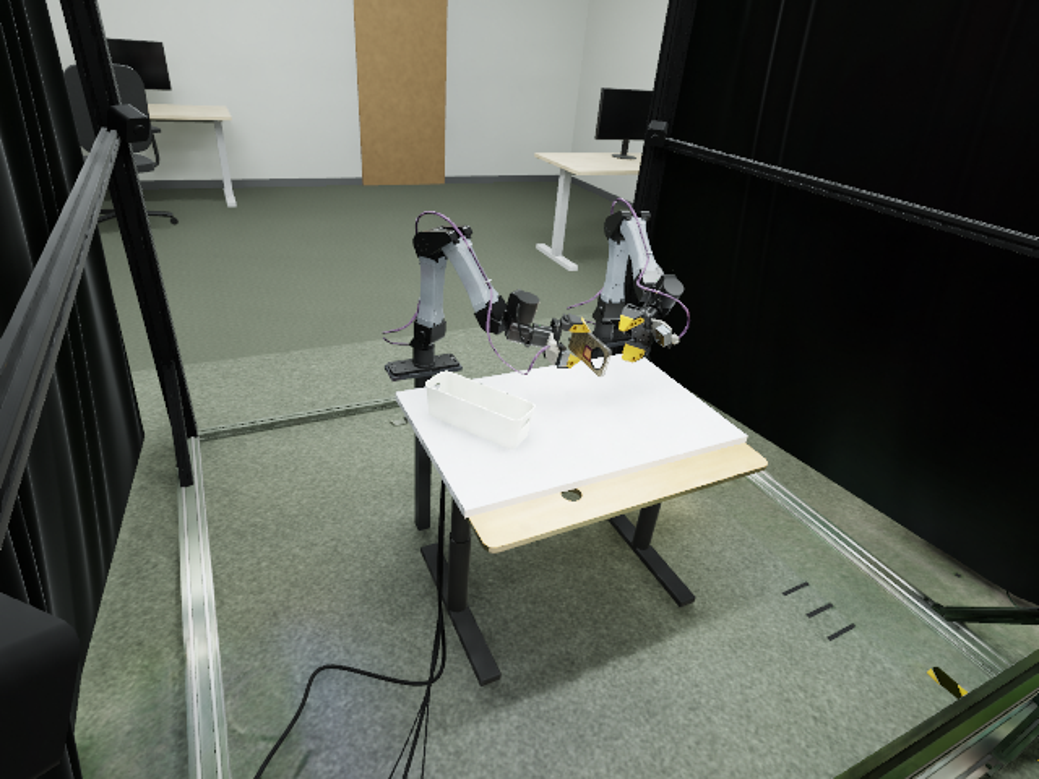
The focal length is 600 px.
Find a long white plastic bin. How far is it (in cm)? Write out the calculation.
Position in the image: (476, 401)
Edges: (427, 388), (529, 429)
Span in pixels = √((529 − 427)² + (429 − 388)²) = 110 px
Actual span ≈ 27.3 cm
Distance = focal length × actual span ÷ span in pixels = 600 × 27.3 ÷ 110 = 148.9 cm
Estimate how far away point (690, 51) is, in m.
2.455
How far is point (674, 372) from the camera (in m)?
3.043
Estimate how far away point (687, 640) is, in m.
1.762
